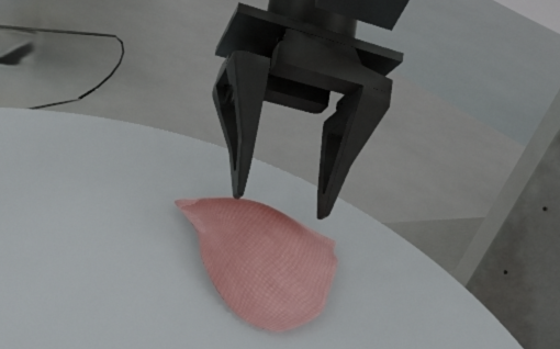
depth from camera for the spot at pixel (355, 120)
(Unit: centimetres)
40.6 centimeters

How far off is the spot at pixel (358, 74) from whoever took this picture? (Unit: centimetres)
40.9 centimeters

In the actual world, the spot at pixel (231, 64) is how far from the spot at pixel (358, 74)? (Unit: centimetres)
7.5 centimeters

what depth is the spot at pixel (231, 64) at
(Unit: centimetres)
39.3 centimeters

Are the camera and the spot at pixel (223, 126) separated by more than 90 centimeters?
No

Which is the far one, the spot at pixel (281, 53) or the spot at pixel (436, 256)?
The spot at pixel (436, 256)

The spot at pixel (355, 120) to the spot at pixel (436, 256), how far? (Unit: centimetres)
59.8 centimeters

